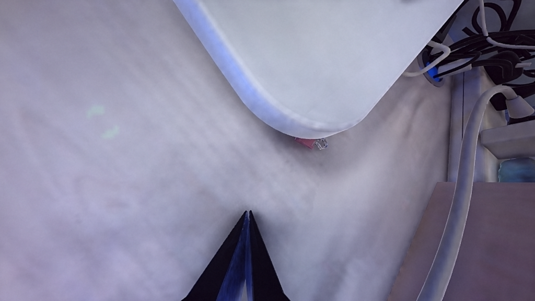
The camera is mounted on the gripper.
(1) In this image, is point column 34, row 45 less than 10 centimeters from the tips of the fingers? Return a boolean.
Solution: false
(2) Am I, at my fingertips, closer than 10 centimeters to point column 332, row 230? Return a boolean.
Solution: true
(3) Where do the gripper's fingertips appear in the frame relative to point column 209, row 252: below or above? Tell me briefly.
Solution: The gripper's fingertips appear above point column 209, row 252 in the frame.
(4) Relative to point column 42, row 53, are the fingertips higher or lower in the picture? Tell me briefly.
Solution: The fingertips are lower in the picture.
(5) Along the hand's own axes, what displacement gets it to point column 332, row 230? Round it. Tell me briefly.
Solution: Move 7 centimeters right, 3 centimeters down and 1 centimeter forward.
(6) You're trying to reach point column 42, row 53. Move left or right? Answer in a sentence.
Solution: With the gripper as reference, point column 42, row 53 sits to the left.
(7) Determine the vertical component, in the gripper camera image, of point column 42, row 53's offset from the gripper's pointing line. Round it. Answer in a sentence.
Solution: Looking through the wrist camera, the vertical separation between the gripper's forward line and point column 42, row 53 is 10 centimeters up.
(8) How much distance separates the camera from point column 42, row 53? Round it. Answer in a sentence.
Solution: Seen from the camera, point column 42, row 53 lies at a depth of 9 centimeters.
